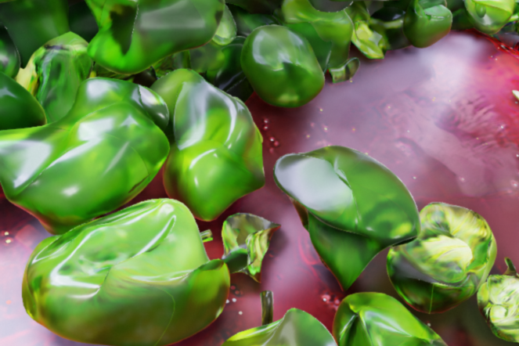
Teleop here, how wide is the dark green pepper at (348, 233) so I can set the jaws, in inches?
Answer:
2.9 in
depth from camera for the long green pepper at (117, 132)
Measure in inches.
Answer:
14.7 in
